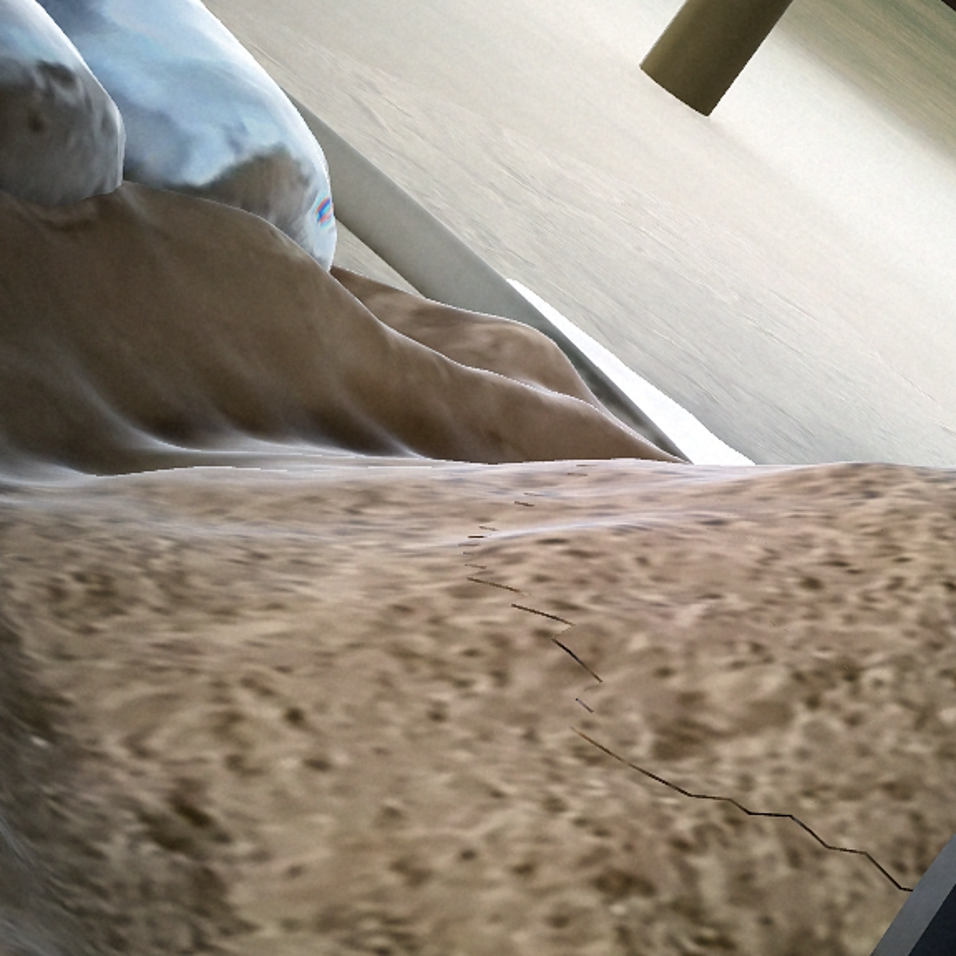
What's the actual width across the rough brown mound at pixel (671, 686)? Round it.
Approximately 7 centimetres.
